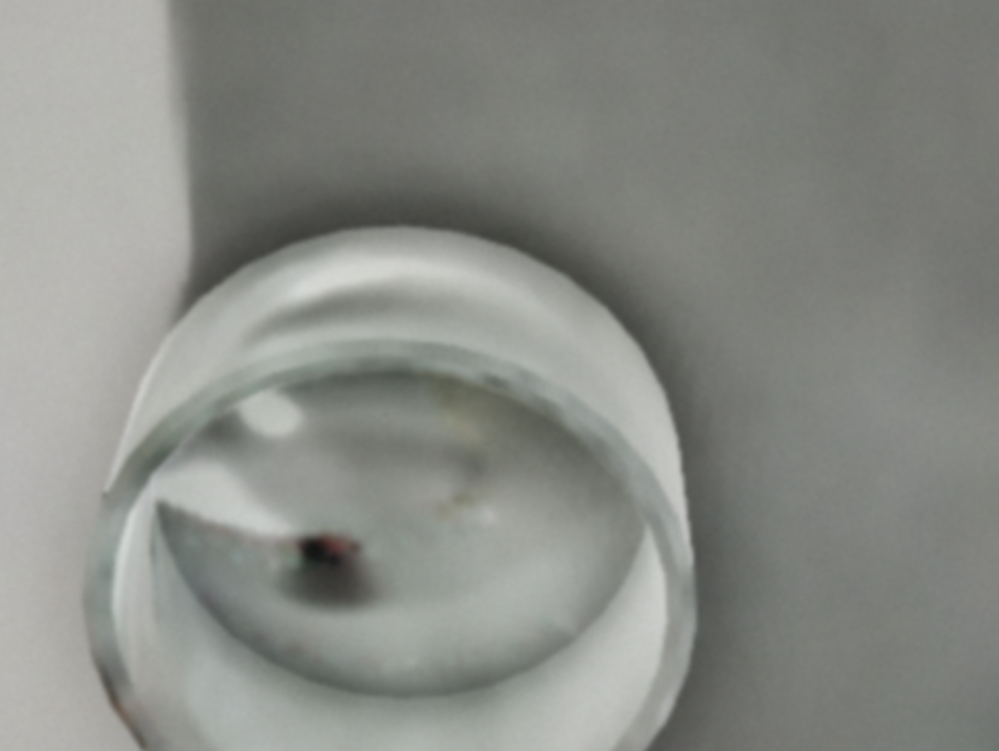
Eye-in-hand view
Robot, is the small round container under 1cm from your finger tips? No.
